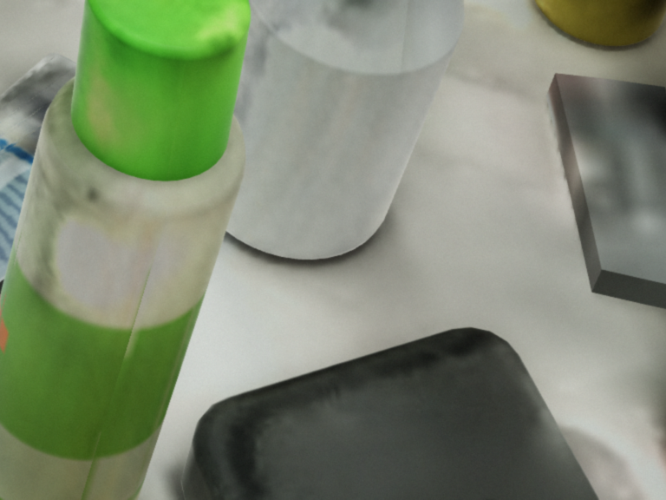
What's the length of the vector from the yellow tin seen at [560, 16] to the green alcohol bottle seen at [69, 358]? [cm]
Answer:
19.3 centimeters
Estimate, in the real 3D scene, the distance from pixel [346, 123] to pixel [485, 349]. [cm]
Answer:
4.6 centimeters
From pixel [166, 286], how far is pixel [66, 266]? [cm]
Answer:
1.5 centimeters
